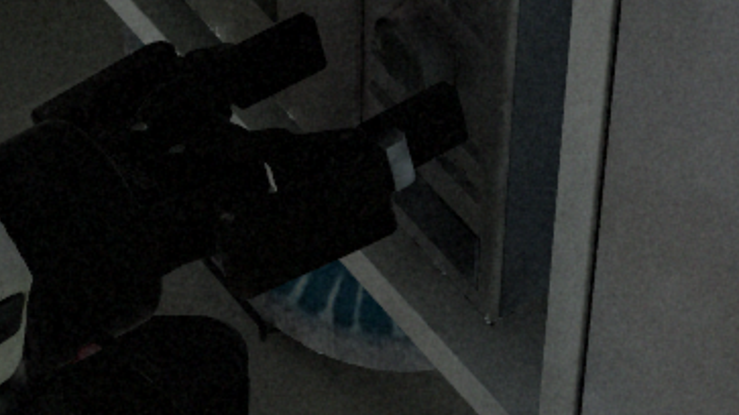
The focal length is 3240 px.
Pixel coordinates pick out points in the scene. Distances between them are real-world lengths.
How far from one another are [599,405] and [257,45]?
0.17 metres

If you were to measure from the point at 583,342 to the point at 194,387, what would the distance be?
0.34 meters

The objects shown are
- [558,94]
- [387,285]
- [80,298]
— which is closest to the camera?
[80,298]

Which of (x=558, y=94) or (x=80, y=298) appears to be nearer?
(x=80, y=298)

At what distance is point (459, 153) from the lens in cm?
115.7

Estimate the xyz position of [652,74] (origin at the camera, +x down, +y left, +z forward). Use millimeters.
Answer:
(-41, -86, 988)

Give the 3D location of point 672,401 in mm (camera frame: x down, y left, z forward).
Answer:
(65, -101, 1078)

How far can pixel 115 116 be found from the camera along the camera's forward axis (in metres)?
1.15

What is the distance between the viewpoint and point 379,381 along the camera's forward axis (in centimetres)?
185.6

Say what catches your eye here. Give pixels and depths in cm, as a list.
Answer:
- microwave button [467, 249]: 118.7 cm
- microwave dial [424, 43]: 111.7 cm

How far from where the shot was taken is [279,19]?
1.23 m

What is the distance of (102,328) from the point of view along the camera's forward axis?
1.05 meters

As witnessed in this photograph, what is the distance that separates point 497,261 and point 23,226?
0.21 meters

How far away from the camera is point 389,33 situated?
1126 mm

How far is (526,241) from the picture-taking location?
1.18 meters

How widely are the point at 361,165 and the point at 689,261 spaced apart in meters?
0.11

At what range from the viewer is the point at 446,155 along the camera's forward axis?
1167mm
